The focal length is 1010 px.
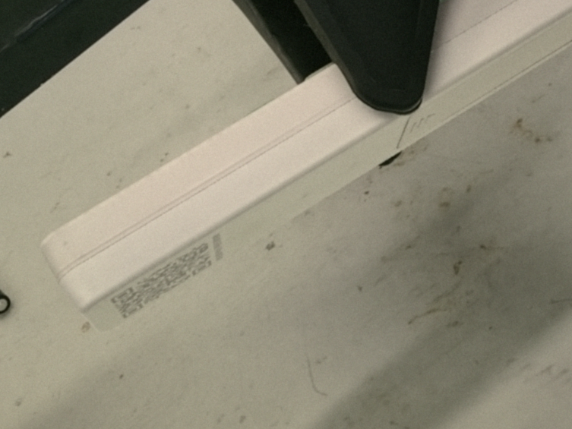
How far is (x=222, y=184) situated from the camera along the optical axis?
22.5cm

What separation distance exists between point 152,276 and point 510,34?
0.101 metres

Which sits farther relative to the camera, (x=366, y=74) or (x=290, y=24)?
(x=290, y=24)

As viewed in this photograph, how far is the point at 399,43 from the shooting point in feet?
0.757

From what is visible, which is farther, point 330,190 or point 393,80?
point 330,190

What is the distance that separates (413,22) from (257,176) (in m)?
0.051

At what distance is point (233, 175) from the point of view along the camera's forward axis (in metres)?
0.225

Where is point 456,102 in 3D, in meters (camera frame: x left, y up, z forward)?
(-0.043, 0.028, 0.253)

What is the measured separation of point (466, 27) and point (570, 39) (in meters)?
0.045

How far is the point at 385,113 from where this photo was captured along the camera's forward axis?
0.231 meters

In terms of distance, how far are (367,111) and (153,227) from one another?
5.5cm

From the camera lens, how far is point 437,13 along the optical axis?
0.238 meters

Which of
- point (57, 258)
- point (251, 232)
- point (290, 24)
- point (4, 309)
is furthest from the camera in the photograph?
point (4, 309)

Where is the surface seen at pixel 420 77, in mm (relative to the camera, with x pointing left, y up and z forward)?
(-30, 31, 228)

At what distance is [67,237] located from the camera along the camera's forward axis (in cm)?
22.1

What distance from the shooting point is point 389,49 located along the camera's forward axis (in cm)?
23.0

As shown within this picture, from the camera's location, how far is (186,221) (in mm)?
222
